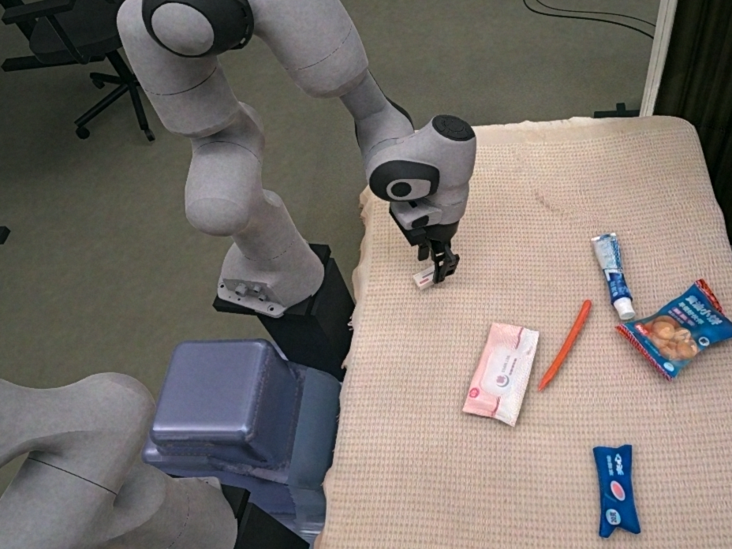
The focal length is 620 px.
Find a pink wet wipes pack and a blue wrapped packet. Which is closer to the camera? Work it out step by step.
Pink wet wipes pack: at (513, 353), depth ≈ 108.8 cm
Blue wrapped packet: at (619, 469), depth ≈ 94.9 cm
Compare the depths: 94.9 < 108.8
Closer to the camera: blue wrapped packet
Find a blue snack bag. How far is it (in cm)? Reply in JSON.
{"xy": [692, 309], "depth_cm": 106.1}
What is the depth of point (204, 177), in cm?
92.5
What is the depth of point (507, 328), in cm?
111.9
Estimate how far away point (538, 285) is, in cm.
118.5
